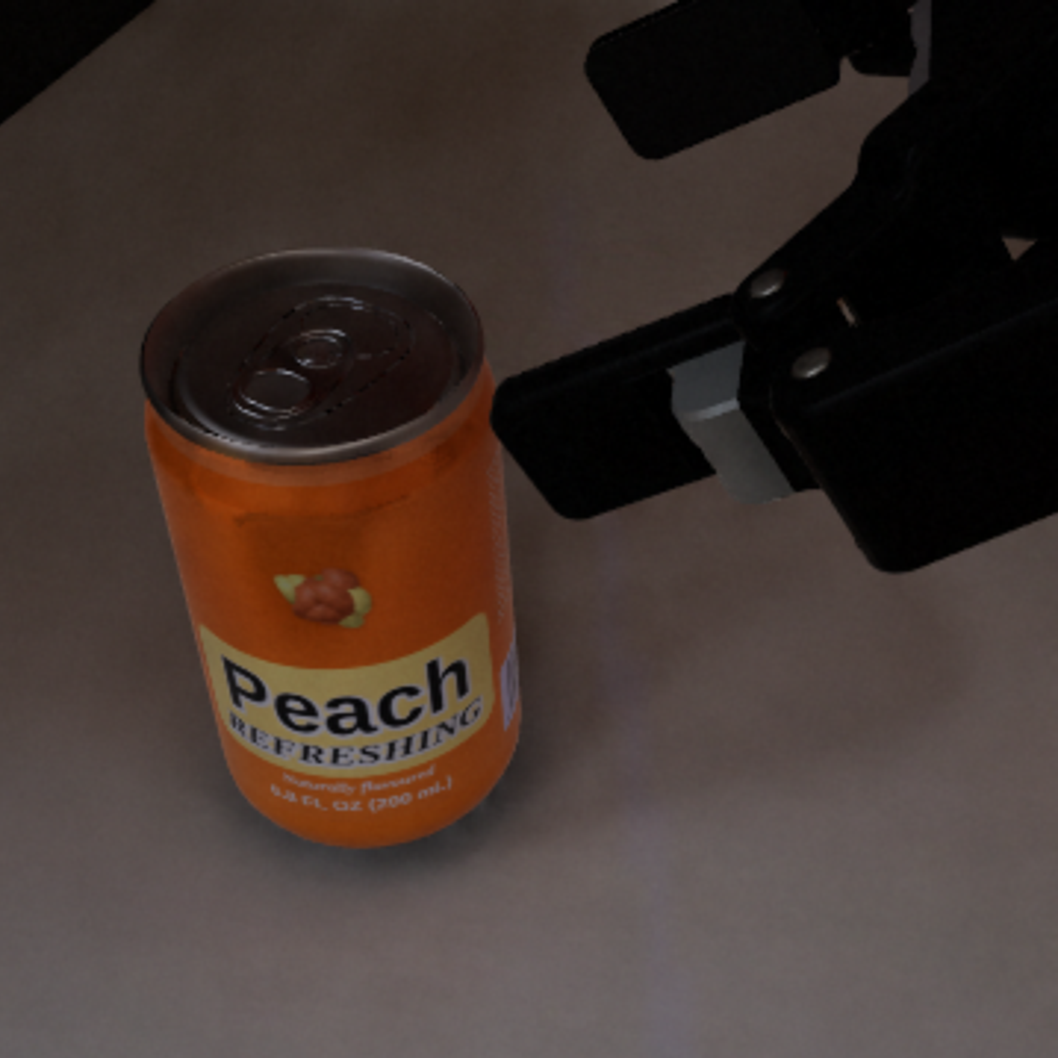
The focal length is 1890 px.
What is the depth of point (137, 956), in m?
0.337
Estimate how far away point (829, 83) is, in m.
0.308
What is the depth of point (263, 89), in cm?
54.0
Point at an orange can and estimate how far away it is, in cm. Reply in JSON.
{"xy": [322, 531], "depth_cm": 28.9}
